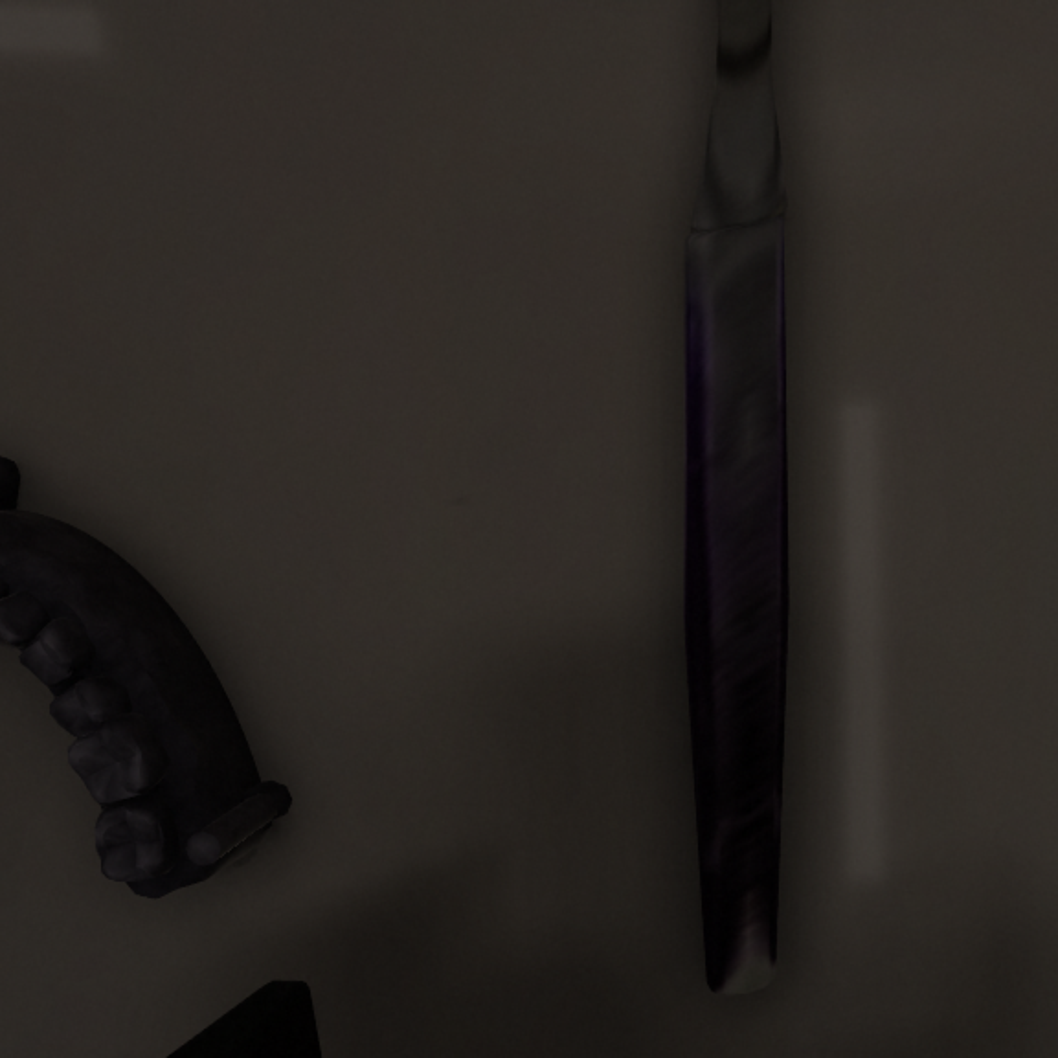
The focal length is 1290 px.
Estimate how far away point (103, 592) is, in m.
0.18
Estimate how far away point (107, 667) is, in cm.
17.7
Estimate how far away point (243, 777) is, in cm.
19.1
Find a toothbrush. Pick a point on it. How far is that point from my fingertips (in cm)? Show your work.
Where the fingertips would meet: pixel (741, 1044), depth ≈ 10.4 cm
Toothbrush: pixel (739, 785), depth ≈ 18.6 cm
Forward = object depth - fingertip depth = 18.6 - 10.4 = 8.2 cm
Right of the fingertips ≈ 0.1 cm
Down from the fingertips ≈ -0.5 cm
Distance = √(forward² + right² + down²) = √(8.2² + 0.1² + (-0.5)²) = 8.2 cm
